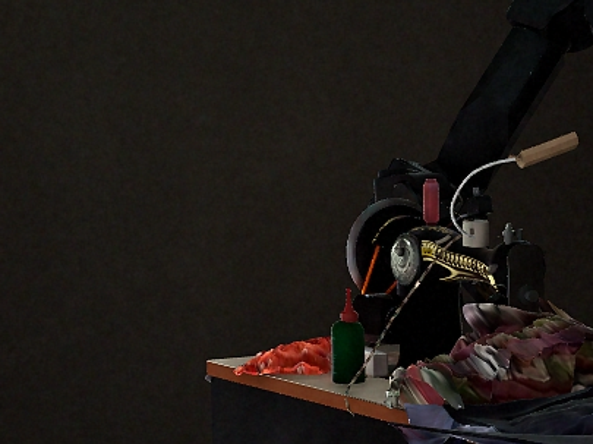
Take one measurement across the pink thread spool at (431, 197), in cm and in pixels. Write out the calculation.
True size ≈ 5.9 cm
Opposite edges: (431, 178), (431, 225)
Apparent size = 225 - 178 = 47 px
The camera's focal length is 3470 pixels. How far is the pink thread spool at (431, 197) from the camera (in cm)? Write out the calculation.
Depth = focal length * true size / apparent size = 3470 * 5.9 / 47 = 435.6 cm
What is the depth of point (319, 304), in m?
6.42
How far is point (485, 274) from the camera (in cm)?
425.0
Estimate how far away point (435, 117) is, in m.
6.51
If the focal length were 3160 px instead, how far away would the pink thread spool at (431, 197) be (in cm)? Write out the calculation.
Depth = focal length * true size / apparent size = 3160 * 5.9 / 47 = 396.7 cm
